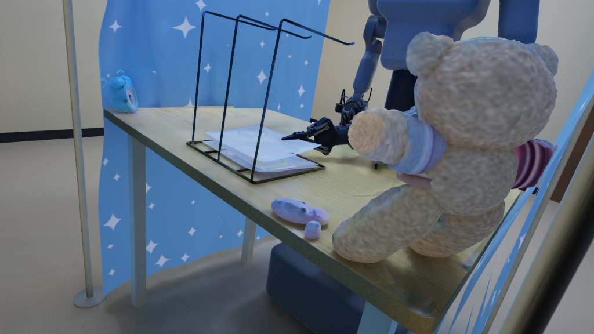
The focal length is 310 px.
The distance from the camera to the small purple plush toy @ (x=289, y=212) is 45.2 centimetres.
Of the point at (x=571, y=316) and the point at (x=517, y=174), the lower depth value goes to the point at (x=517, y=174).
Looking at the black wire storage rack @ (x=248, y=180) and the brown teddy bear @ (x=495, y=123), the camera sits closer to the brown teddy bear.
